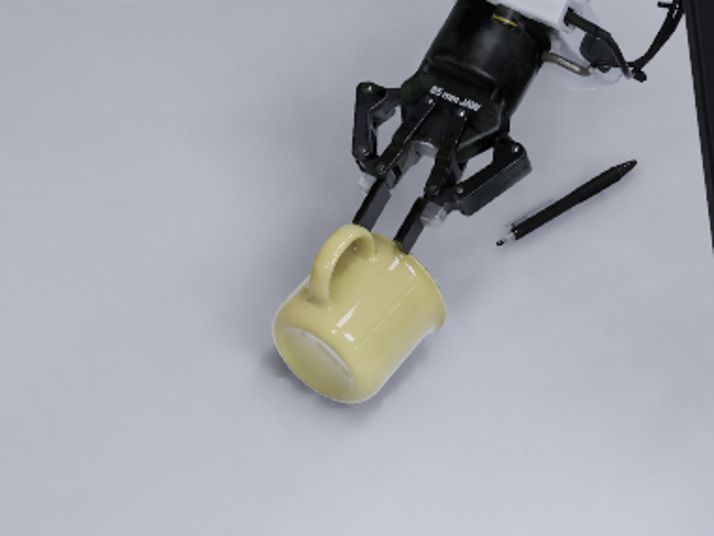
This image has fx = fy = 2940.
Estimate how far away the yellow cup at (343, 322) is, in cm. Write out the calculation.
Physical span: about 11.8 cm
Endpoints: (294, 372), (412, 255)
Apparent span = sqrt((412 - 294)^2 + (372 - 255)^2) = 166 px
Distance from the camera = focal length * physical span / apparent span = 2940 * 11.8 / 166 = 209.0 cm
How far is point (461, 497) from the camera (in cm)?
198.0
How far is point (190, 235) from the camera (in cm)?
215.2
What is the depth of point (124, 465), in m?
1.986
